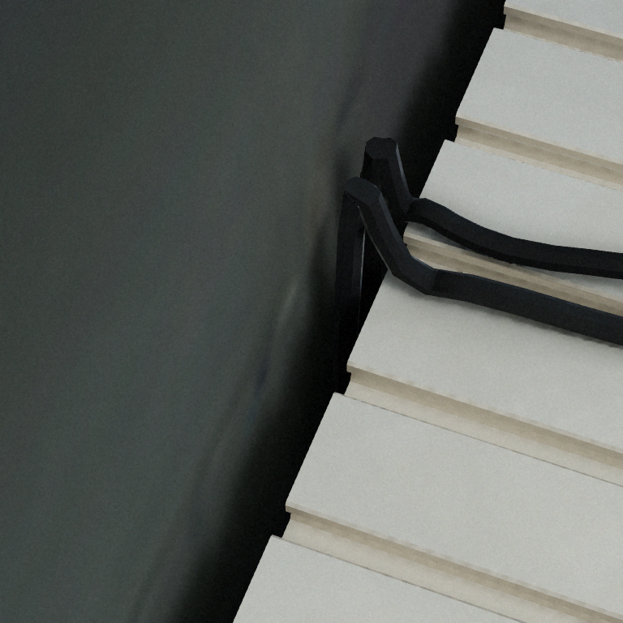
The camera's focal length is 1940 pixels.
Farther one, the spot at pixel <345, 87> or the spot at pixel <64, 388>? The spot at pixel <345, 87> is further away.
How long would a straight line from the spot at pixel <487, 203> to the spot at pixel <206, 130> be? roughly 136 mm
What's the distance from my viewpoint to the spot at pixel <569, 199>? 489 mm.
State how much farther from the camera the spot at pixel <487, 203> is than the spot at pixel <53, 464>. That's about 146 mm.
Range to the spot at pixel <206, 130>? Maybe 369 mm.
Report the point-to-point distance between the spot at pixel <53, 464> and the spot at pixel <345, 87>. I get 156 mm.
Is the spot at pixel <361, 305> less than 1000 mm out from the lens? yes
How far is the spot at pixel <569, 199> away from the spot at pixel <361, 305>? That's roughly 68 mm.
